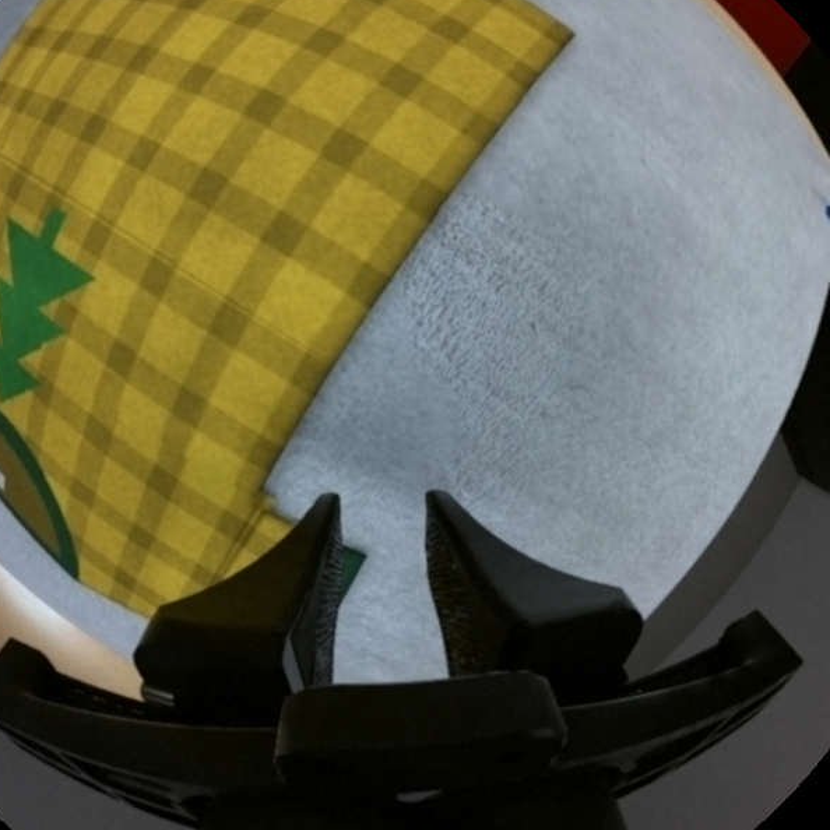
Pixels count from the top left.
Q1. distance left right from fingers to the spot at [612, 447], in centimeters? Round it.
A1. Looks like 12 centimeters to the right.

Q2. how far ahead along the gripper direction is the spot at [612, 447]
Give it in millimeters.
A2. Close to 55 millimeters.

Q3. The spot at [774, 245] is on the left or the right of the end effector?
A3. The answer is right.

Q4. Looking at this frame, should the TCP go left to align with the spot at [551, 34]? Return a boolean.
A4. False

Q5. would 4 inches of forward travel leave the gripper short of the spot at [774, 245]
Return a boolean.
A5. False

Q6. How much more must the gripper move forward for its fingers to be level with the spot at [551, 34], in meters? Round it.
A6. Still 0.06 meters.

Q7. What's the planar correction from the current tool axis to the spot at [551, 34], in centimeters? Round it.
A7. Shift 8 centimeters to the right and 20 centimeters up.

